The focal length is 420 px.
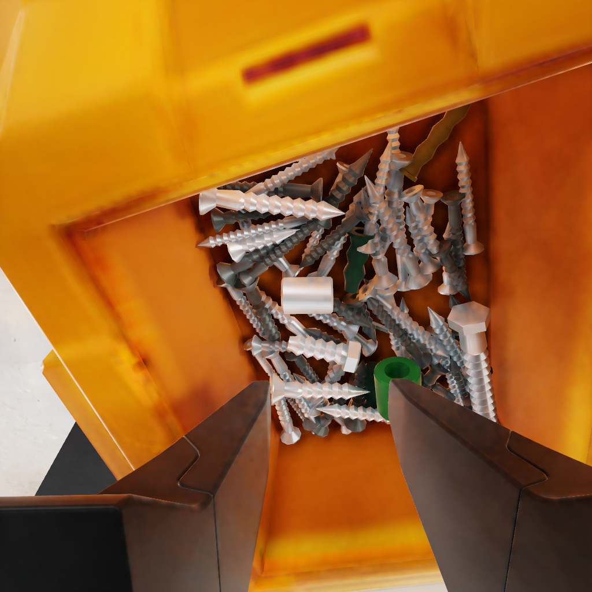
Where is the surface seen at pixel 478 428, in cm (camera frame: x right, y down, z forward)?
(3.1, 2.3, 7.3)

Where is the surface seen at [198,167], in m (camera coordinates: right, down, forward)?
(-0.016, -0.021, 0.068)

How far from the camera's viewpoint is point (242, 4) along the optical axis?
0.220ft

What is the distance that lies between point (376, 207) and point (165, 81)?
2.67 inches

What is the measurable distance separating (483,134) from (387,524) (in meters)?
0.12

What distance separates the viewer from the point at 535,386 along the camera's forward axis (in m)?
0.12

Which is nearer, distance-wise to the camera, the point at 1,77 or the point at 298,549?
the point at 1,77

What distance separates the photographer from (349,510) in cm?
14.4

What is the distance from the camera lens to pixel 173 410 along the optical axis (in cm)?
9.9

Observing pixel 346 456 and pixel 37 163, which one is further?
pixel 346 456

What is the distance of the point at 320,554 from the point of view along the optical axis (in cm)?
13.5

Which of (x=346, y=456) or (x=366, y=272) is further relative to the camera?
(x=346, y=456)

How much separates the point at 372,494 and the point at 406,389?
7.1 cm

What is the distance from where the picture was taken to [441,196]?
11.8 cm

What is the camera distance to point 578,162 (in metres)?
0.08

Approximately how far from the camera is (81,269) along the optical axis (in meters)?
0.08
